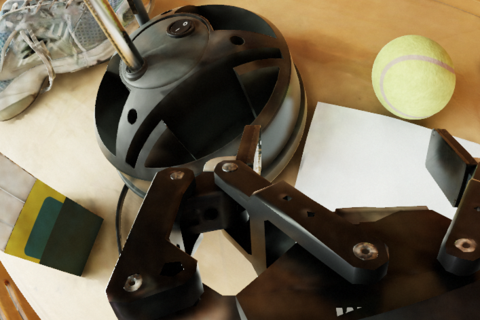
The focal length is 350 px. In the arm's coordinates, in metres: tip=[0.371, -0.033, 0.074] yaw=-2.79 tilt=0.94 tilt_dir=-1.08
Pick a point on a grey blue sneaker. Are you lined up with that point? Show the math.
Grey blue sneaker: at (53, 31)
Going straight down, the gripper lands at: (343, 190)
Error right in the picture: about -0.274 m
Error up in the picture: about 0.158 m
Picture right, in the arm's axes = (cos(yaw), sin(yaw)) = (cos(-2.79), sin(-2.79)) = (-0.939, -0.344)
Picture up, in the arm's axes = (-sin(yaw), cos(yaw)) = (0.344, -0.939)
Move = error right * picture right + error up * picture up = -0.274 * (-0.939, -0.344) + 0.158 * (0.344, -0.939) = (0.312, -0.054) m
Goal = tip + move = (0.371, -0.033) + (0.312, -0.054) = (0.683, -0.087) m
Length of the move = sqrt(0.312^2 + (-0.054)^2) = 0.317 m
Lined up (within 0.02 m)? 0.317 >= 0.02, so no
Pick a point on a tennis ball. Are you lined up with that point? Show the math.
Tennis ball: at (413, 83)
Going straight down, the gripper lands at: (343, 190)
Error right in the picture: about 0.051 m
Error up in the picture: about 0.052 m
Picture right, in the arm's axes = (cos(yaw), sin(yaw)) = (cos(-2.79), sin(-2.79)) = (-0.939, -0.344)
Picture up, in the arm's axes = (-sin(yaw), cos(yaw)) = (0.344, -0.939)
Move = error right * picture right + error up * picture up = 0.051 * (-0.939, -0.344) + 0.052 * (0.344, -0.939) = (-0.030, -0.066) m
Goal = tip + move = (0.371, -0.033) + (-0.030, -0.066) = (0.341, -0.099) m
Length of the move = sqrt((-0.030)^2 + (-0.066)^2) = 0.072 m
Lined up (within 0.02 m)? 0.072 >= 0.02, so no
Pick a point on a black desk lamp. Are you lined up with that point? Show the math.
Black desk lamp: at (183, 74)
Going straight down, the gripper lands at: (343, 190)
Error right in the picture: about -0.090 m
Error up in the picture: about 0.048 m
Picture right, in the arm's axes = (cos(yaw), sin(yaw)) = (cos(-2.79), sin(-2.79)) = (-0.939, -0.344)
Picture up, in the arm's axes = (-sin(yaw), cos(yaw)) = (0.344, -0.939)
Move = error right * picture right + error up * picture up = -0.090 * (-0.939, -0.344) + 0.048 * (0.344, -0.939) = (0.101, -0.014) m
Goal = tip + move = (0.371, -0.033) + (0.101, -0.014) = (0.472, -0.047) m
Length of the move = sqrt(0.101^2 + (-0.014)^2) = 0.102 m
Lined up (within 0.02 m)? 0.102 >= 0.02, so no
